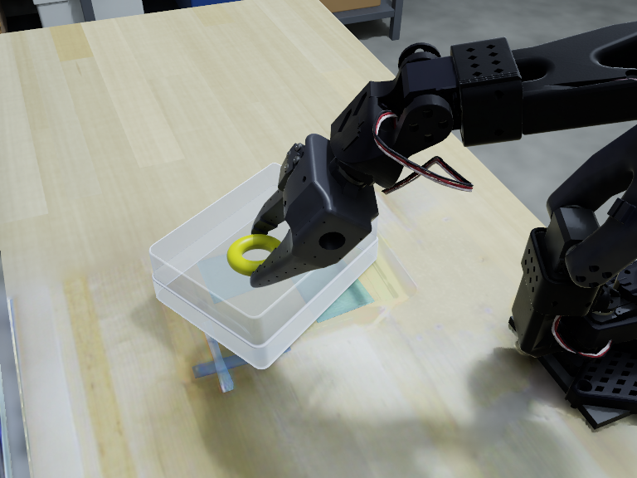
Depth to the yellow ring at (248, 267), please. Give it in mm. Roughly 411 millimeters
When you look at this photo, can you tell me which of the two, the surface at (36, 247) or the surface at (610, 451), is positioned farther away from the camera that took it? The surface at (36, 247)
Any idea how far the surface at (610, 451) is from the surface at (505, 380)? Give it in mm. Roughly 78 millimeters
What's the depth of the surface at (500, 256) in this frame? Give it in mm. Roughly 549 millimeters
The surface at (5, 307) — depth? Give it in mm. Roughly 481 millimeters
